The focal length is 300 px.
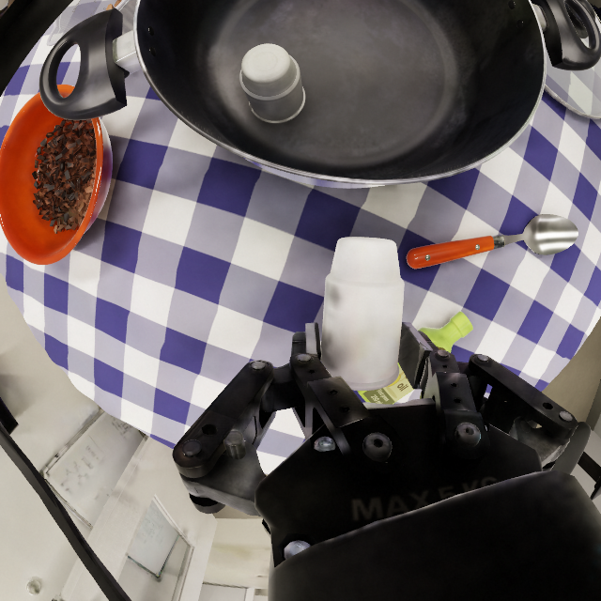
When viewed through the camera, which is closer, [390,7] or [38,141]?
[390,7]

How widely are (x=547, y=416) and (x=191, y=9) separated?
318mm

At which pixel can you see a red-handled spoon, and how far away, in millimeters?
(542, 230), 223 millimeters

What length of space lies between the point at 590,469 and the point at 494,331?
3.758 ft

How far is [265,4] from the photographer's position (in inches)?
6.54

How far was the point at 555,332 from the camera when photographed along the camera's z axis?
263 mm

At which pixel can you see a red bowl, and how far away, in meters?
(27, 223), 0.207 meters

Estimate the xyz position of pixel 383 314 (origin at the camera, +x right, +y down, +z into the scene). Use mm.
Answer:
(37, 6, 130)

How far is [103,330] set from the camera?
0.275 m

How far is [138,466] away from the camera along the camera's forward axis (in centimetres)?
96.4

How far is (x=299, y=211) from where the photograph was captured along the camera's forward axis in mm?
234

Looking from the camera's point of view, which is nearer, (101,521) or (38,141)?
(38,141)

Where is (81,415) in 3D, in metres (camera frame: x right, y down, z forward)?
(-0.990, 0.519, 1.014)

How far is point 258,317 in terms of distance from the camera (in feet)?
0.868

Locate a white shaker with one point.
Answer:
(369, 343)

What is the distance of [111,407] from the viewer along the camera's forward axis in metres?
0.310

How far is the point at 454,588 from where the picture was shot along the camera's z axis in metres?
0.019

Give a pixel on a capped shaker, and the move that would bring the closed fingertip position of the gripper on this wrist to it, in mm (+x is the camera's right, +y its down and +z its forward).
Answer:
[277,74], offset (-45, -150, -31)

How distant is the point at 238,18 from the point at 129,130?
0.142 m

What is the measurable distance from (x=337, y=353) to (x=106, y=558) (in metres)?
1.193

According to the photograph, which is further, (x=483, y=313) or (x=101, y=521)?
(x=101, y=521)
